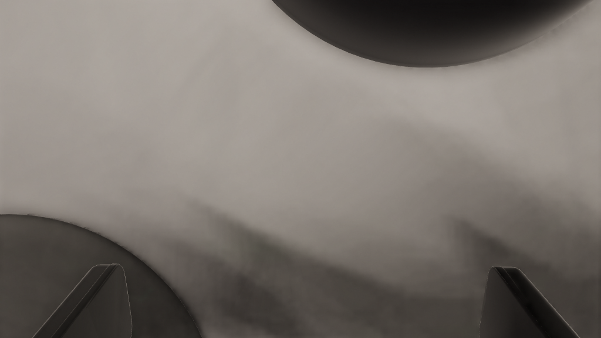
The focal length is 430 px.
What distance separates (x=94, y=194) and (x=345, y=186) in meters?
0.105

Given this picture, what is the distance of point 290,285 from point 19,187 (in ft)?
0.398

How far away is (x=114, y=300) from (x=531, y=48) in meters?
0.168

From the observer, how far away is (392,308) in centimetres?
18.3

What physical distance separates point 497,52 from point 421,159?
0.049 meters

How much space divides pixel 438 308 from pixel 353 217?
0.179 ft

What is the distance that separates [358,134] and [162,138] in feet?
0.264

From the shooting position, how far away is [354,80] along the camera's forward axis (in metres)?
0.169

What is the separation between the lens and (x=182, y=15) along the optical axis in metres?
0.167

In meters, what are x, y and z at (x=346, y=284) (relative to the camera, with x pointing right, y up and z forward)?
(0.020, -0.050, 0.182)

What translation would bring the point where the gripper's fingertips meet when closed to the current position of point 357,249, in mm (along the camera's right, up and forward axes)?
(23, -7, 65)

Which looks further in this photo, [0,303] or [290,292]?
[290,292]

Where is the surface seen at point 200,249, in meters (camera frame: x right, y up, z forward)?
(-0.043, -0.034, 0.181)

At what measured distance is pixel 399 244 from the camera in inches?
7.05

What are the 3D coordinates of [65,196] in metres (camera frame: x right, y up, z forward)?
(-0.099, -0.011, 0.179)

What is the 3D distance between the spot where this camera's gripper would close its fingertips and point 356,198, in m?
0.067

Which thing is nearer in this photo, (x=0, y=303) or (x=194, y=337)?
(x=0, y=303)

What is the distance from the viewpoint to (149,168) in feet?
0.579

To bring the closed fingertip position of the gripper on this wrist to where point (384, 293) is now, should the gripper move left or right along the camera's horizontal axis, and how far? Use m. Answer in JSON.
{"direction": "right", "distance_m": 0.035}

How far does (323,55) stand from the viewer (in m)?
0.168

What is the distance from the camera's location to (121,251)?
0.585 ft

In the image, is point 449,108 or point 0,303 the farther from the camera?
point 449,108

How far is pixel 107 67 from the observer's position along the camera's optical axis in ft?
0.560

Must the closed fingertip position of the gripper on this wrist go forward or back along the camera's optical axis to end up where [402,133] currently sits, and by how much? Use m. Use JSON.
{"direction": "forward", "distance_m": 0.057}

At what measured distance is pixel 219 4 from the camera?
0.166 m
